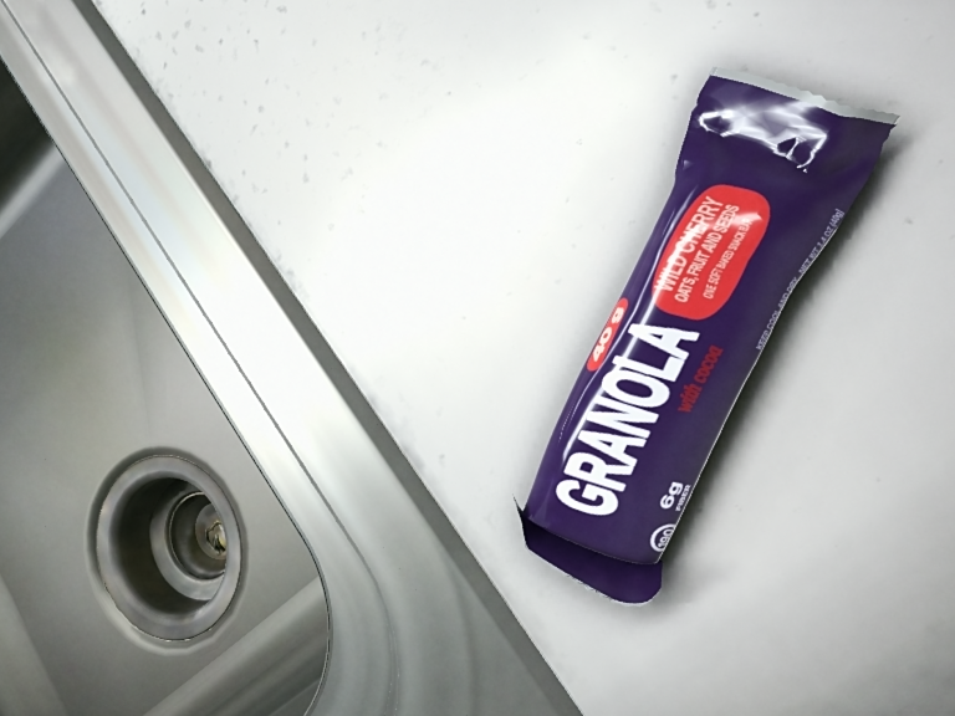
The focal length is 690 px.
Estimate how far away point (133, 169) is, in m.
0.262
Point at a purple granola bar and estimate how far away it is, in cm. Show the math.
Pixel: (705, 286)
Endpoints: (561, 572), (807, 90)
Size in pixels = √((807 - 561)² + (572 - 90)²) = 541 px
True size ≈ 14.4 cm
Depth = focal length × true size / size in pixels = 690 × 14.4 / 541 = 18.4 cm
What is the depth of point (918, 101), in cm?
17.9
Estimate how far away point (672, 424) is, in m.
0.181
